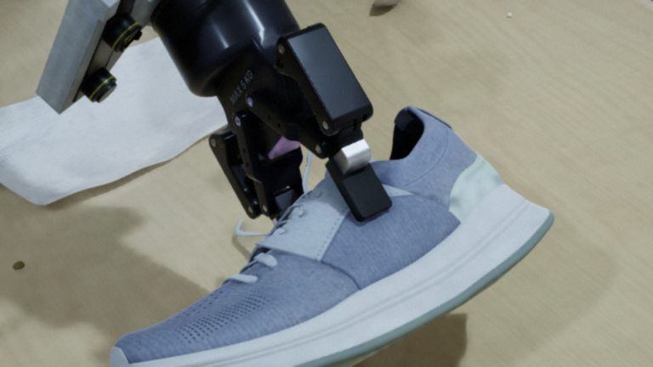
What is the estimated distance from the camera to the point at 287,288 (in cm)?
57.2

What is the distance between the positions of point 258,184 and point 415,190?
4.04 inches

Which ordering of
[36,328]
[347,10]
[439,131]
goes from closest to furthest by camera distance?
[439,131]
[36,328]
[347,10]

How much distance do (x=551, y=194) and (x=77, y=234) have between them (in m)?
0.351

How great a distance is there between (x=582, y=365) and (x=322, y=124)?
9.77 inches

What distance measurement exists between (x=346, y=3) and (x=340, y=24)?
3.9 cm

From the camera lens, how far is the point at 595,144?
897 millimetres

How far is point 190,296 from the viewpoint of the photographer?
0.772 metres

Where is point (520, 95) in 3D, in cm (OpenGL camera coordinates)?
(16.3, 7.4, -95.5)

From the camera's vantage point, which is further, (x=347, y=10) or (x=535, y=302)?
(x=347, y=10)

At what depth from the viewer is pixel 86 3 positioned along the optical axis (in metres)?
0.567

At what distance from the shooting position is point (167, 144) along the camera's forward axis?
2.985ft

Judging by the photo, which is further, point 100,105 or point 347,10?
point 347,10

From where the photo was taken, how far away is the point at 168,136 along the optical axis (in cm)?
91.9

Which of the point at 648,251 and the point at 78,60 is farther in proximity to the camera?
the point at 648,251

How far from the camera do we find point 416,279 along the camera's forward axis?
0.597 meters

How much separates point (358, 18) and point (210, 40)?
1.489 feet

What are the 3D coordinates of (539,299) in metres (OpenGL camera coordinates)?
(0.143, -0.078, -0.761)

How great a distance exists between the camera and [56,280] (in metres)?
0.789

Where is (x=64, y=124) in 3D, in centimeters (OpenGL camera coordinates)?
(-21.5, 4.9, -93.4)

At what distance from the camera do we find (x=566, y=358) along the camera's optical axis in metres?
0.718

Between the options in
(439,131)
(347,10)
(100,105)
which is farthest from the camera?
(347,10)

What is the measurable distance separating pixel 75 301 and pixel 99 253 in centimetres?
4.9
